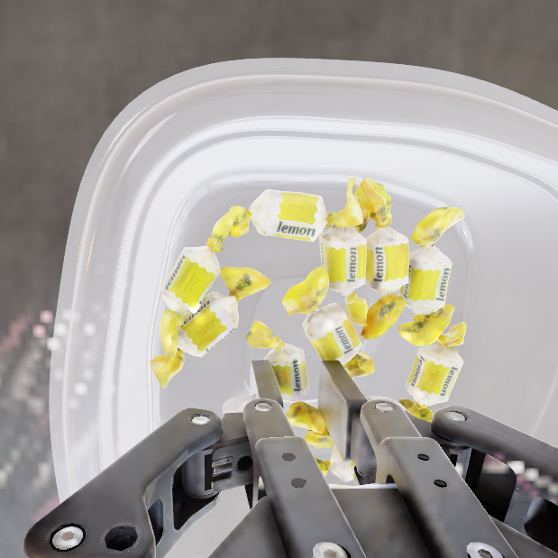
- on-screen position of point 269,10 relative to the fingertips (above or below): above
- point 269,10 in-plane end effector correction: 0.5 inches to the left / 4.9 inches up
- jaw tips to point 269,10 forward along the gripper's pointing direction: 0.4 inches
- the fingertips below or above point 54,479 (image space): above
